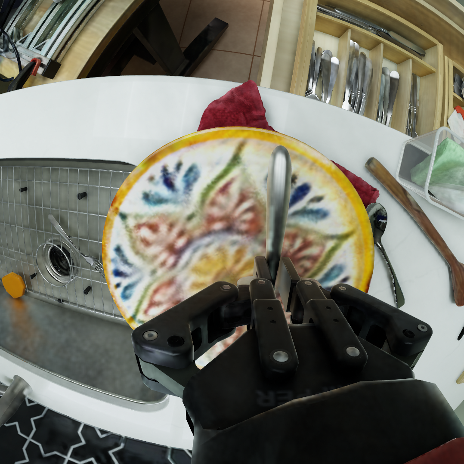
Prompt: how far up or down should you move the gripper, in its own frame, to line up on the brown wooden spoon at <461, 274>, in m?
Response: 0.049 down

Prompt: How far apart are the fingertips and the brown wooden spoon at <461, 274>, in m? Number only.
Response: 0.320

